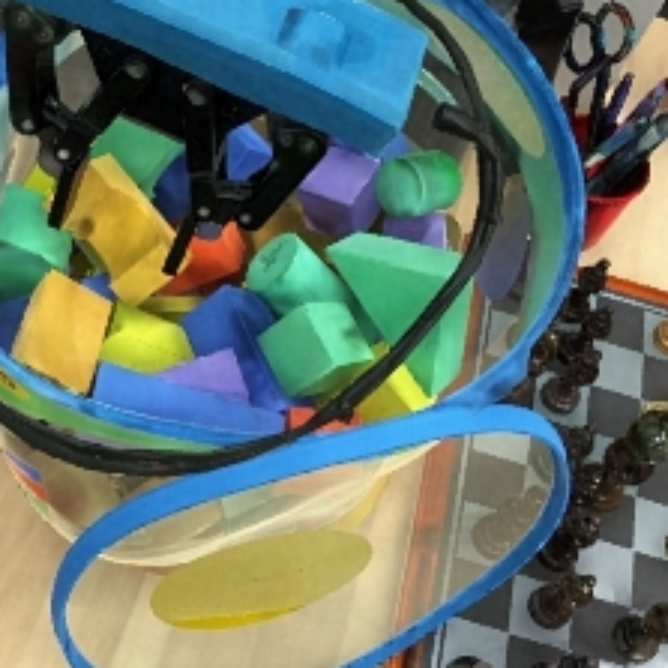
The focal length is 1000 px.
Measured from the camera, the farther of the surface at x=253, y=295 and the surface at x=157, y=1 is the surface at x=253, y=295.
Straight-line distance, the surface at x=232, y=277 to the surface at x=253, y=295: 2.3 in.
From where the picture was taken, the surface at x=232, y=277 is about 23.5 in away.
